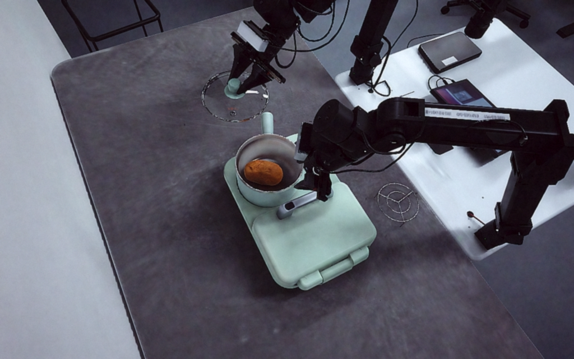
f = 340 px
Looking at this photo, what's the depth of the green breakfast machine at <304, 254>?
Answer: 74.8 cm
Which is farther away in this picture, the spot at pixel <378, 94> or the orange brown potato at <263, 169>?
Answer: the spot at pixel <378, 94>
I'd like to know which is nearer the camera: the black flat box at <442, 50> or the spot at pixel <332, 297>.
Answer: the spot at pixel <332, 297>
how far away is the spot at pixel <187, 30> from the camera in this shot
Answer: 117.6 cm
